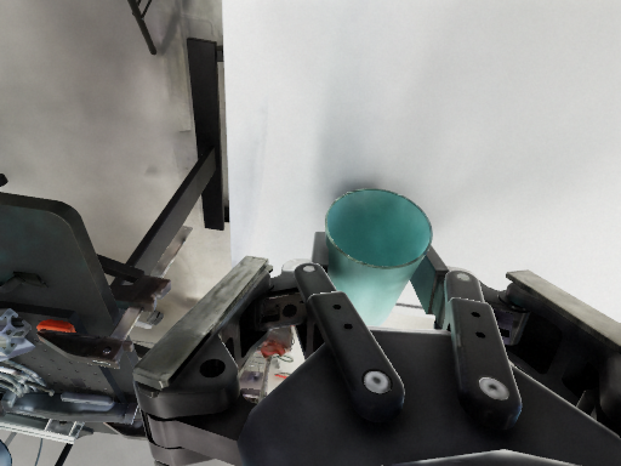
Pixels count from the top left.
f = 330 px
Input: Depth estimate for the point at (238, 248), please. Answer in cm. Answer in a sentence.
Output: The point at (238, 248) lies at roughly 20.4 cm from the camera.
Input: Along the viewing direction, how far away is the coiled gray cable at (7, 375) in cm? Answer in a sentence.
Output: Along the camera's viewing axis, the coiled gray cable at (7, 375) is 44.4 cm out.
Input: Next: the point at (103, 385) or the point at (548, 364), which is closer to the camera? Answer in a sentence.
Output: Between the point at (103, 385) and the point at (548, 364), the one that comes first in depth is the point at (548, 364).
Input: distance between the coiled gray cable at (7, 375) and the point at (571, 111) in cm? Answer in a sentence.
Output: The Euclidean distance from the coiled gray cable at (7, 375) to the point at (571, 111) measures 65.1 cm.
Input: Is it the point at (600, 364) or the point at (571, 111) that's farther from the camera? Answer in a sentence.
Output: Of the point at (600, 364) and the point at (571, 111), the one farther from the camera is the point at (571, 111).
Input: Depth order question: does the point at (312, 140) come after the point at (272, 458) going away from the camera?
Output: Yes
